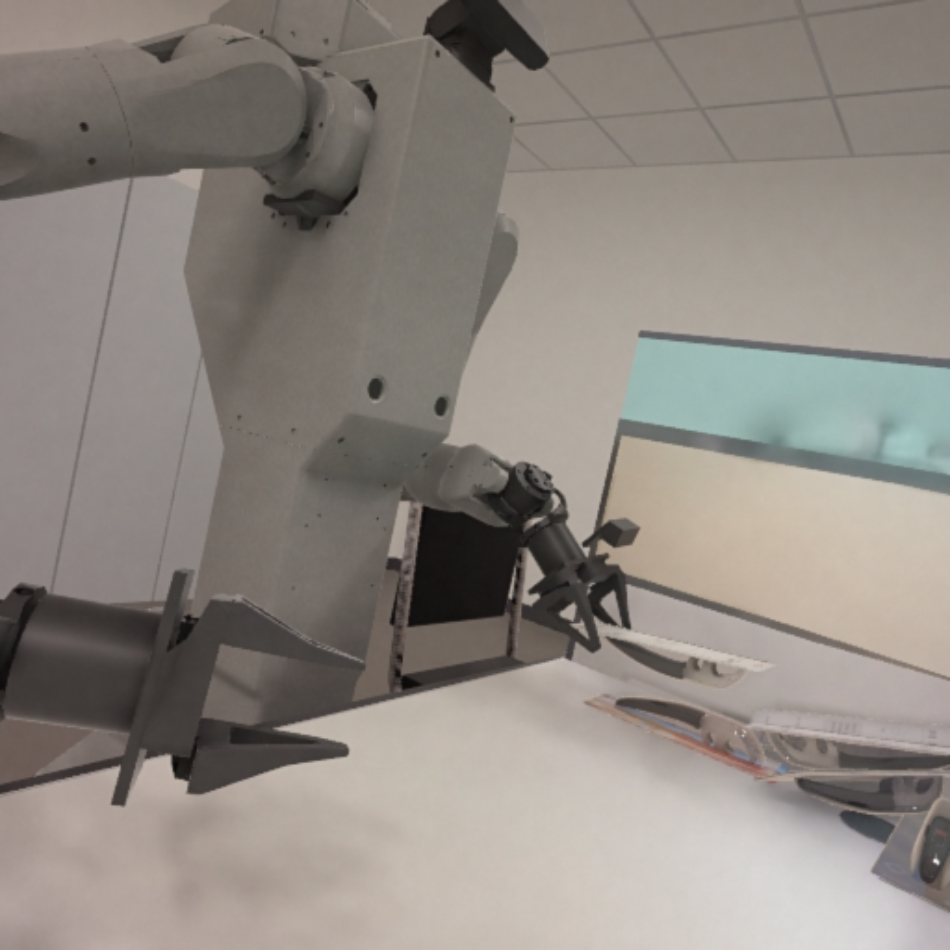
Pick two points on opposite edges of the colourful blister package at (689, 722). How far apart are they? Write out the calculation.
Actual size: about 4.7 cm
Endpoints: (680, 745), (697, 707)
Size in pixels = sqrt((697 - 680)^2 + (745 - 707)^2) = 42 px
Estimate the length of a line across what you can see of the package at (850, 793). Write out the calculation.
Actual size: about 3.8 cm
Endpoints: (850, 770), (850, 810)
Size in pixels = 810 - 770 = 40 px
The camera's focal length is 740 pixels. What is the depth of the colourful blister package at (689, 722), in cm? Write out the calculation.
Distance = focal length * actual size / size in pixels = 740 * 4.7 / 42 = 82.8 cm
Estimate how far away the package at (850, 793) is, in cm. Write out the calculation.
Distance = focal length * actual size / size in pixels = 740 * 3.8 / 40 = 70.3 cm
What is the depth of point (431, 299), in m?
0.879
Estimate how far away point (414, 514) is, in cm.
159.4
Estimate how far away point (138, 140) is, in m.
0.686
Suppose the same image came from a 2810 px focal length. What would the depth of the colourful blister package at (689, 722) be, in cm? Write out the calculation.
Distance = focal length * actual size / size in pixels = 2810 * 4.7 / 42 = 314.5 cm
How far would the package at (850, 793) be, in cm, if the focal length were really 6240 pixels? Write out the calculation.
Distance = focal length * actual size / size in pixels = 6240 * 3.8 / 40 = 592.8 cm
